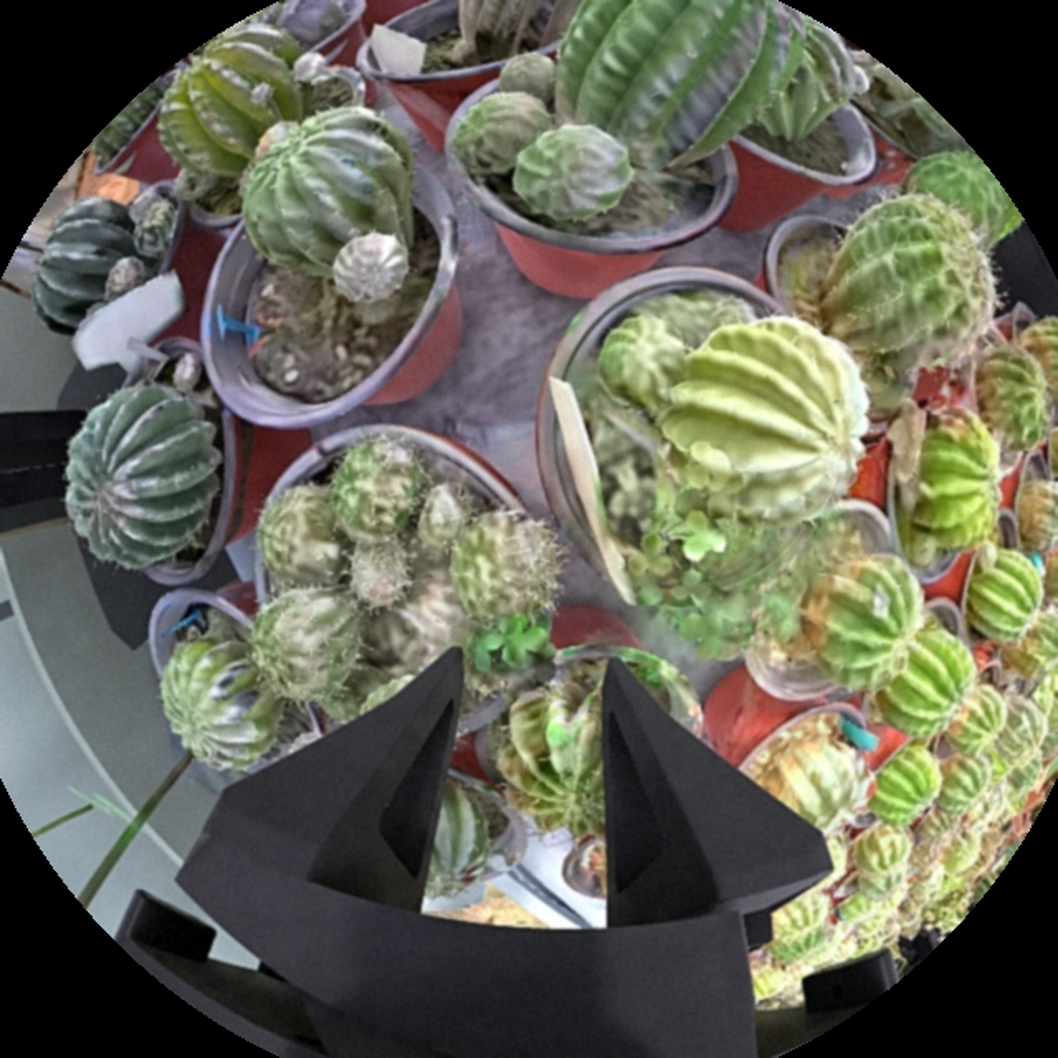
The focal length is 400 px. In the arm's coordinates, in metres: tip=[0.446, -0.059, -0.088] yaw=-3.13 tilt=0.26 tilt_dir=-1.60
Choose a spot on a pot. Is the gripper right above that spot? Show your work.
Pot: at (600, 176)
Going straight down, the gripper lands at: (534, 661)
Error right in the image ≈ 0.011 m
Error up in the image ≈ 0.142 m
Image right, in the arm's axes = (cos(yaw), sin(yaw)) = (cos(-3.13), sin(-3.13)) = (-1.000, -0.012)
Image up, in the arm's axes = (-sin(yaw), cos(yaw)) = (0.012, -1.000)
Move = error right · image right + error up · image up = 0.011 · (-1.000, -0.012) + 0.142 · (0.012, -1.000) = (-0.009, -0.142) m
Target = tip + move = (0.446, -0.059) + (-0.009, -0.142) = (0.437, -0.201) m
Distance to move = √((-0.009)² + (-0.142)²) = 0.142 m
Lined up (within 0.02 m)? 0.142 ≥ 0.02, so no
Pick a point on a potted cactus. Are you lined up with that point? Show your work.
Potted cactus: at (328, 209)
Going straight down, the gripper lands at: (534, 661)
Error right in the image ≈ -0.065 m
Error up in the image ≈ 0.129 m
Image right, in the arm's axes = (cos(yaw), sin(yaw)) = (cos(-3.13), sin(-3.13)) = (-1.000, -0.012)
Image up, in the arm's axes = (-sin(yaw), cos(yaw)) = (0.012, -1.000)
Move = error right · image right + error up · image up = -0.065 · (-1.000, -0.012) + 0.129 · (0.012, -1.000) = (0.067, -0.128) m
Target = tip + move = (0.446, -0.059) + (0.067, -0.128) = (0.513, -0.187) m
Distance to move = √(0.067² + (-0.128)²) = 0.144 m
Lined up (within 0.02 m)? 0.144 ≥ 0.02, so no
